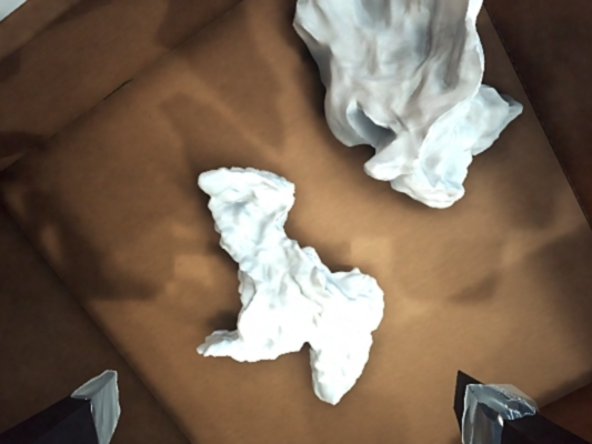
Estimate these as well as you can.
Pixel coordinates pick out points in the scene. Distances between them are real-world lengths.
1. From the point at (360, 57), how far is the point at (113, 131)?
around 8.8cm
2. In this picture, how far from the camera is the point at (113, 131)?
around 14.0cm
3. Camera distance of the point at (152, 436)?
around 15.1cm
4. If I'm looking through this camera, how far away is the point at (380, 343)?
around 16.1cm
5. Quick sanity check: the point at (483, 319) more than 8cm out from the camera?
yes
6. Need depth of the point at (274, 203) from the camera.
around 13.9cm
